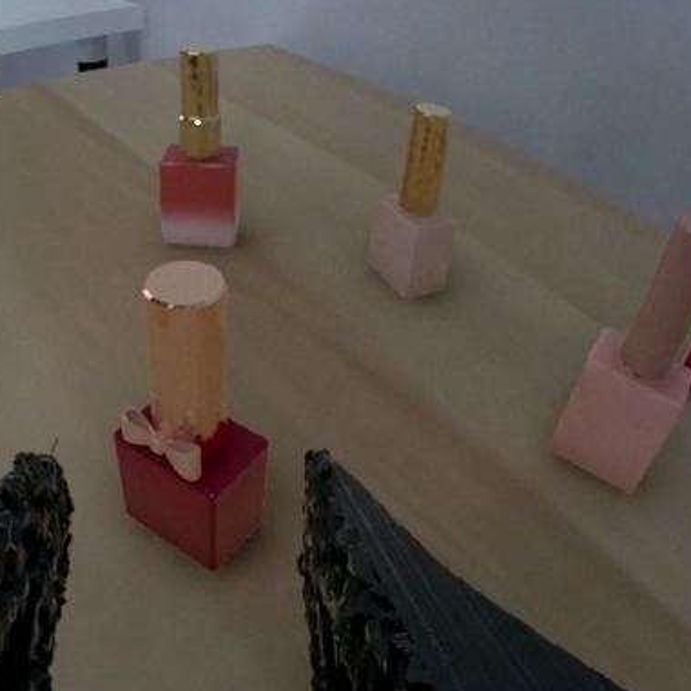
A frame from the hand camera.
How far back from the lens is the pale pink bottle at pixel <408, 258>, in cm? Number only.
24.9

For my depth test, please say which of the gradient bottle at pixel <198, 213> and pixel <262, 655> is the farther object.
gradient bottle at pixel <198, 213>

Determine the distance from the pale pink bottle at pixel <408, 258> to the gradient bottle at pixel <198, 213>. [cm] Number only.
8.9

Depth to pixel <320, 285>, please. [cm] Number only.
26.2

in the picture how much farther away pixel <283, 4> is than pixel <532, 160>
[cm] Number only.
14.0

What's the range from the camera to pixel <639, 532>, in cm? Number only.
18.2

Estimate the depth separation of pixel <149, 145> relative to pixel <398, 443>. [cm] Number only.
15.8

